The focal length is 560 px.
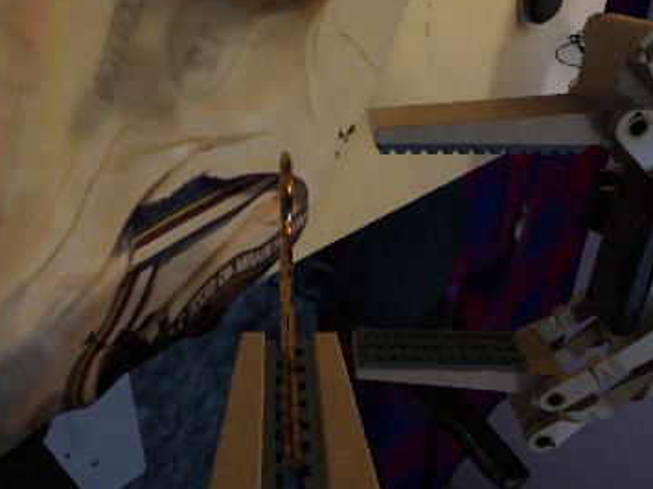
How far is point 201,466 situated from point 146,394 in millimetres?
393

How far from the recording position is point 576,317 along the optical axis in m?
0.204

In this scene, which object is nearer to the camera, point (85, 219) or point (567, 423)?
point (567, 423)

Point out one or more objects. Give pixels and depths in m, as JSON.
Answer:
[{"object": "black remote control", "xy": [545, 4], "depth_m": 0.531}, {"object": "small scissors", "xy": [291, 438], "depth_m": 0.084}]

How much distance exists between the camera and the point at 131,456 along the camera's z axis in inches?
38.49

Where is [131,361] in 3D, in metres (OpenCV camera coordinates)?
(-0.111, 0.067, 0.311)

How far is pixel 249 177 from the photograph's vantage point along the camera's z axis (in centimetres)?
33.4

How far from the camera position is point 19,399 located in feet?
0.855

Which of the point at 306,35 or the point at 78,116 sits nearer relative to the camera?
the point at 78,116

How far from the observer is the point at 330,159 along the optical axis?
0.389 metres

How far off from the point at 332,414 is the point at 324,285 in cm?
171.3

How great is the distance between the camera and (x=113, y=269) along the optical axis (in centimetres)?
27.2

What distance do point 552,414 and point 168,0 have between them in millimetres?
238

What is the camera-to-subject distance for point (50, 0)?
0.664 ft

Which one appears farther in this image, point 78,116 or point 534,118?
point 78,116

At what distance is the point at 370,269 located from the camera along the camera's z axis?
111.7 centimetres

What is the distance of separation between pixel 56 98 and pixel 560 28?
0.577 m

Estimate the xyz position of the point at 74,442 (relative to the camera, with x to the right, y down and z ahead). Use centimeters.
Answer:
(-40.6, 31.9, 86.8)
